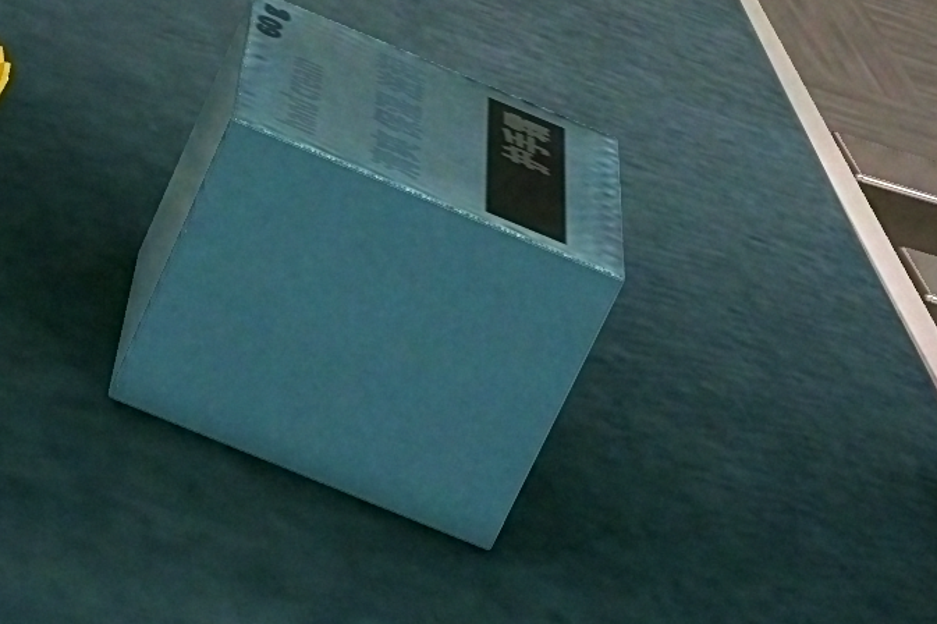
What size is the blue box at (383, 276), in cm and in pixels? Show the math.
True span: about 9.7 cm
Opposite edges: (167, 187), (584, 359)
Span in pixels = sqrt((584 - 167)^2 + (359 - 187)^2) = 451 px
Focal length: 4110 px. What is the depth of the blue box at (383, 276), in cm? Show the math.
Depth = focal length * true span / span in pixels = 4110 * 9.7 / 451 = 88.4 cm
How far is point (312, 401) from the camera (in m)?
0.838
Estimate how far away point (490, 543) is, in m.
0.848
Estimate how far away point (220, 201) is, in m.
0.821
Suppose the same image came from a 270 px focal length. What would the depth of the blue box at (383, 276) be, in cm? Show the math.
Depth = focal length * true span / span in pixels = 270 * 9.7 / 451 = 5.8 cm
